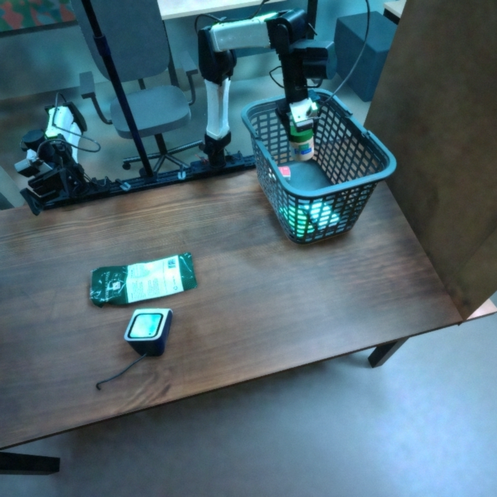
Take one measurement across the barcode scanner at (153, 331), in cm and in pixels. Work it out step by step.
Real span ≈ 10.2 cm
Edges: (128, 325), (168, 335)
Apparent span = √((168 − 128)² + (335 − 325)²) = 41 px
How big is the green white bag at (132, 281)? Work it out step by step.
Real span ≈ 29.9 cm
Edges: (89, 289), (194, 271)
Apparent span = √((194 − 89)² + (289 − 271)²) = 107 px
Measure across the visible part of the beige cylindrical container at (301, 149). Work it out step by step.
Real span ≈ 6.5 cm
Edges: (290, 152), (313, 147)
Apparent span = √((313 − 290)² + (152 − 147)²) = 24 px
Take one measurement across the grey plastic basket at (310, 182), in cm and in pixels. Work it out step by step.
Real span ≈ 38.1 cm
Edges: (258, 180), (381, 141)
Apparent span = √((381 − 258)² + (180 − 141)²) = 129 px
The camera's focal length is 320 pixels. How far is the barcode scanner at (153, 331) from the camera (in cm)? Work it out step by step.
Distance = focal length × real span ÷ apparent span = 320 × 10.2 ÷ 41 = 79.6 cm
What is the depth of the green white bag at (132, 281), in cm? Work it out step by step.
Distance = focal length × real span ÷ apparent span = 320 × 29.9 ÷ 107 = 89.4 cm
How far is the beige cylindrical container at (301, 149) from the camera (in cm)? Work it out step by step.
Distance = focal length × real span ÷ apparent span = 320 × 6.5 ÷ 24 = 86.7 cm
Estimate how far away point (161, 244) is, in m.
1.024
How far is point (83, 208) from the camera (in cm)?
114.0
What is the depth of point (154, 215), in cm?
110.1
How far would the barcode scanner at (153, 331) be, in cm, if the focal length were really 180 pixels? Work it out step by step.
Distance = focal length × real span ÷ apparent span = 180 × 10.2 ÷ 41 = 44.8 cm
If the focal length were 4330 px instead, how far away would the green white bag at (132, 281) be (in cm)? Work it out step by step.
Distance = focal length × real span ÷ apparent span = 4330 × 29.9 ÷ 107 = 1210.0 cm
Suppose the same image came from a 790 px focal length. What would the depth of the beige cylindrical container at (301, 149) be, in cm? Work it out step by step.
Distance = focal length × real span ÷ apparent span = 790 × 6.5 ÷ 24 = 214.0 cm
